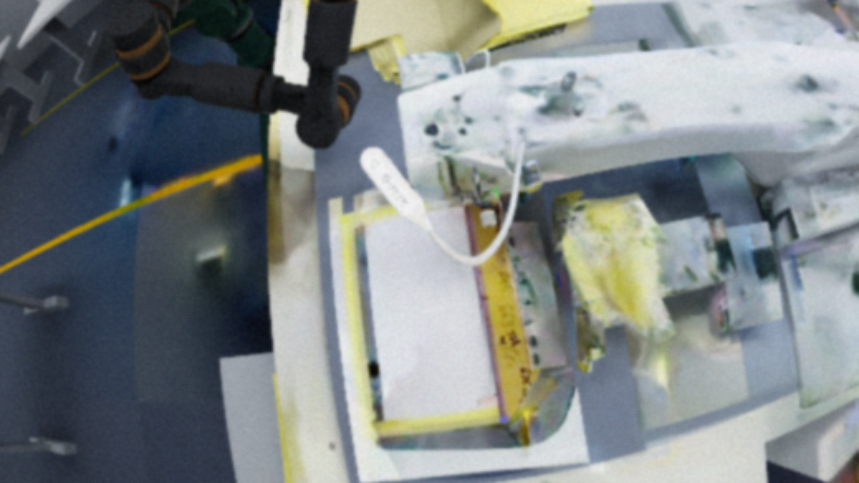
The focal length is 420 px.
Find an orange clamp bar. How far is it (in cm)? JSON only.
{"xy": [522, 291], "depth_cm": 62.3}
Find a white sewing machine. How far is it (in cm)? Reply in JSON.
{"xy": [581, 116], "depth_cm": 41.0}
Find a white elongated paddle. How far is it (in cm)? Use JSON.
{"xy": [412, 204], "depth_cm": 46.2}
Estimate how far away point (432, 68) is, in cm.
47.5
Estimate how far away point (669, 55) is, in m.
0.422
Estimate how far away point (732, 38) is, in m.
0.675
